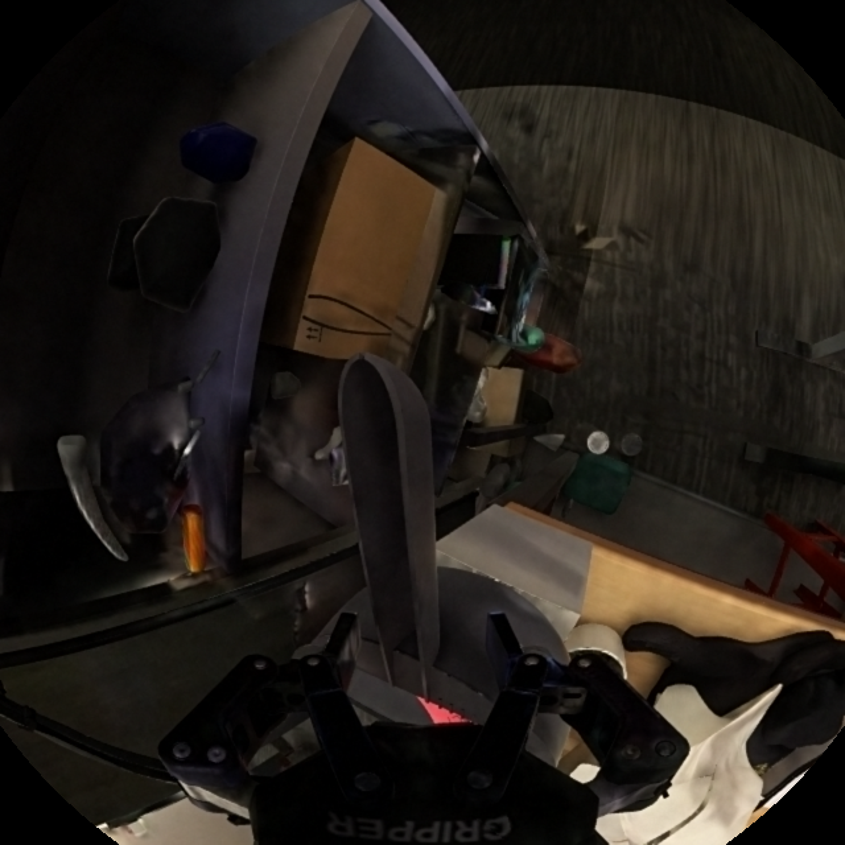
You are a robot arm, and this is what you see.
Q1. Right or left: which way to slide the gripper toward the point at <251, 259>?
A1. Left

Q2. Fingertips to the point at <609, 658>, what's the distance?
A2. 26.1 centimeters

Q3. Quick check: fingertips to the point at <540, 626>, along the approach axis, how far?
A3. 2.1 centimeters

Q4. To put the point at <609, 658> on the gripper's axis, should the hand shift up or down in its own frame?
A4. Down

